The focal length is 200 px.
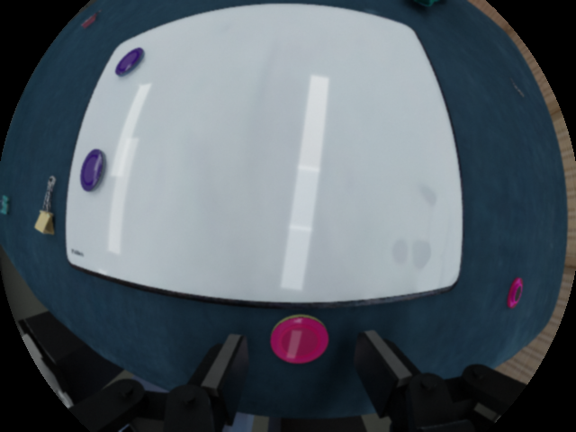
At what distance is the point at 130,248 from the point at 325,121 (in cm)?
13.3

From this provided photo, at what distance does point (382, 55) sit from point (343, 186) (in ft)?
0.353

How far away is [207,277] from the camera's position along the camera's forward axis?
0.307 feet

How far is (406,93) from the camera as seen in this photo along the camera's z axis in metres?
0.099

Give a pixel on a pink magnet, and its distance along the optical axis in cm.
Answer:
(305, 336), 9.0 cm

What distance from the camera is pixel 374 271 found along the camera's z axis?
3.70 inches

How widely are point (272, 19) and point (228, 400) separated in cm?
21.6

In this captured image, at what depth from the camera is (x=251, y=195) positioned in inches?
3.76

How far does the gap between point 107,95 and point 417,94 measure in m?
0.239

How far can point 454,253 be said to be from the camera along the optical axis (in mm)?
94

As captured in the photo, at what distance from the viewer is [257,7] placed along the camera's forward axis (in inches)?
4.02

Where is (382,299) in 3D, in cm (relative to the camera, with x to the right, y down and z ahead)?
(5.1, 4.5, 9.4)

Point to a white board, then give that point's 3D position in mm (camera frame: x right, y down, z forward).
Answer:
(334, 187), at (23, -14, 96)

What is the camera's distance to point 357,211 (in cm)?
9.5

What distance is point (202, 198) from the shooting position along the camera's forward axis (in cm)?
9.5

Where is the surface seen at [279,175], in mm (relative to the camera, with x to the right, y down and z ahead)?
(-4, -20, 96)

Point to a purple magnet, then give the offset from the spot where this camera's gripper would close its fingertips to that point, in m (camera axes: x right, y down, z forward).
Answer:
[89, 184], offset (-0.142, -0.084, 0.015)
